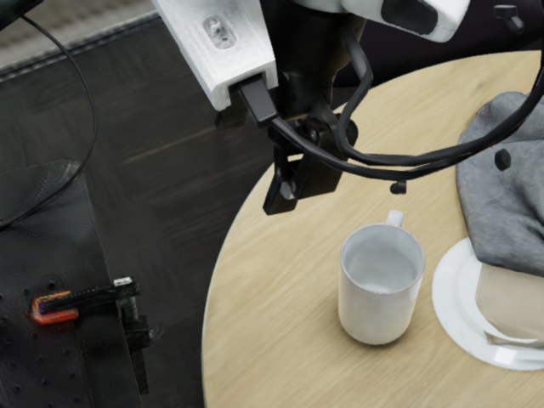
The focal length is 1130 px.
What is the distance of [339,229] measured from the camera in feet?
4.427

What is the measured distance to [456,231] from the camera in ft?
4.426

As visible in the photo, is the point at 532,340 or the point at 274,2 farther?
the point at 532,340

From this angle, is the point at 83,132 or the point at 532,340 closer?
the point at 532,340

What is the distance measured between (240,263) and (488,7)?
2.730 feet

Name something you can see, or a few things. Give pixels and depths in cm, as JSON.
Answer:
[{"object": "brown paper napkin", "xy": [509, 316], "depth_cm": 126.3}, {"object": "white mug", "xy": [380, 260], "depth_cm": 125.3}, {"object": "white plate", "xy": [453, 300], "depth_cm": 128.4}]

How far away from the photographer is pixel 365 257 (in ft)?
4.083

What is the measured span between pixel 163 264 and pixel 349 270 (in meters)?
0.986

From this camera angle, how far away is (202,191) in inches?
90.19

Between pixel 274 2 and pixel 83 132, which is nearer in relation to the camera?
pixel 274 2

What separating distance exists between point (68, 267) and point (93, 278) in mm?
29

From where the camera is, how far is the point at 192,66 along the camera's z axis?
592 mm

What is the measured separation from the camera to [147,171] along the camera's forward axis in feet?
7.613

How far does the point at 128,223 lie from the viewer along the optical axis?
2.241 metres

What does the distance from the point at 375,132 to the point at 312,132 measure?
0.785m

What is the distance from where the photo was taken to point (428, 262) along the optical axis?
1.322m

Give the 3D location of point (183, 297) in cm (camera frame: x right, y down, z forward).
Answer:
(-16.9, 17.7, 214.0)

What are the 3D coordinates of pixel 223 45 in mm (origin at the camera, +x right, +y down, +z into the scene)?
(-25, -82, 585)
